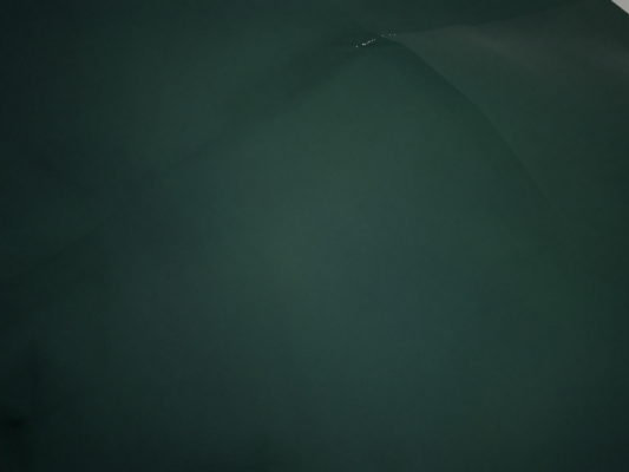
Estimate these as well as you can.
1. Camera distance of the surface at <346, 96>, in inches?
5.2
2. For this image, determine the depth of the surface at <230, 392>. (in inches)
4.6
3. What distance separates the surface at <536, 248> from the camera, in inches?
4.9
